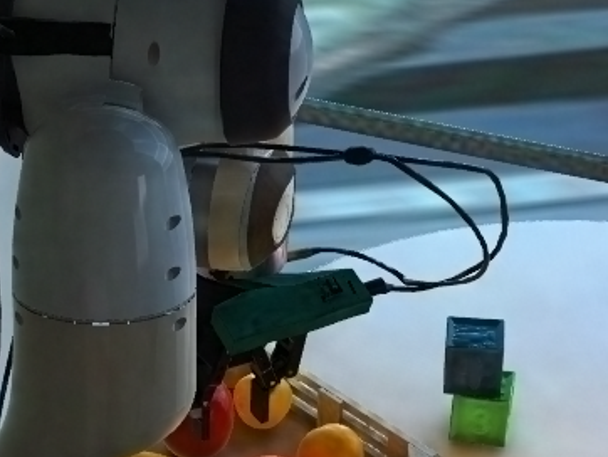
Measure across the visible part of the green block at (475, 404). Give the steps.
Physical span: about 5.7 cm
Edge pixels: (452, 402), (512, 409)
Apparent span = sqrt((512 - 452)^2 + (409 - 402)^2) = 60 px
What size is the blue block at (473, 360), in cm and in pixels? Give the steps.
Physical span: about 7.5 cm
Edge pixels: (471, 394), (476, 317)
Apparent span = sqrt((476 - 471)^2 + (394 - 317)^2) = 77 px
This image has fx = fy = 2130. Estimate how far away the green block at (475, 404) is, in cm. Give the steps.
Distance from the camera = focal length * physical span / apparent span = 2130 * 5.7 / 60 = 202.3 cm
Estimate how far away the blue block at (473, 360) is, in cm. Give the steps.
Distance from the camera = focal length * physical span / apparent span = 2130 * 7.5 / 77 = 207.5 cm
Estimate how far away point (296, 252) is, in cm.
183.1
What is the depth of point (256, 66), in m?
1.234
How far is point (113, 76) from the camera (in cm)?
124.6
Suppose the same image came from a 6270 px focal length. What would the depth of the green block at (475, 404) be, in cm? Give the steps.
Distance from the camera = focal length * physical span / apparent span = 6270 * 5.7 / 60 = 595.6 cm
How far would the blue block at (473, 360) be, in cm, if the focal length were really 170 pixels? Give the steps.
Distance from the camera = focal length * physical span / apparent span = 170 * 7.5 / 77 = 16.6 cm
